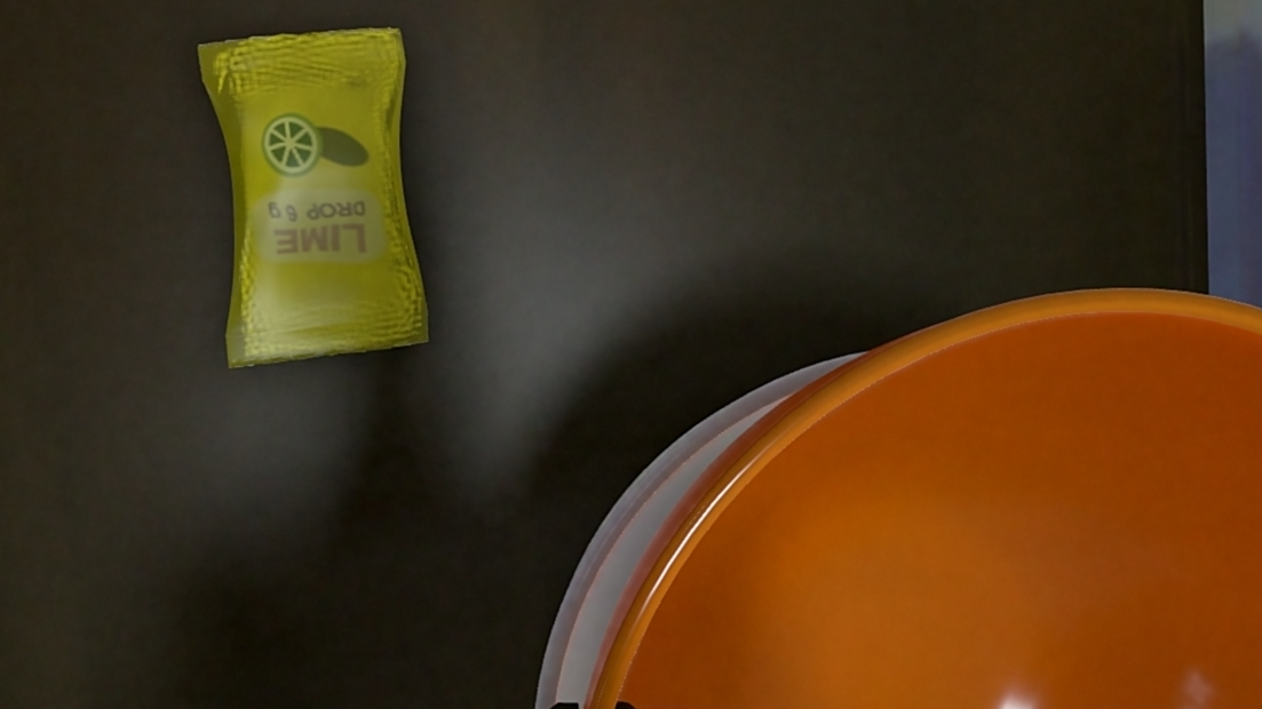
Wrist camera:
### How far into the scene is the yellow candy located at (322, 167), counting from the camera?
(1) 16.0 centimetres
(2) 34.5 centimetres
(1)

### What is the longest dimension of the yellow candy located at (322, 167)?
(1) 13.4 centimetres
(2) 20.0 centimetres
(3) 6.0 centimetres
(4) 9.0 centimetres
(3)

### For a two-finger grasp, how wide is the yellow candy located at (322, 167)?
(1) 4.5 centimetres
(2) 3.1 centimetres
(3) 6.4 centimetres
(2)

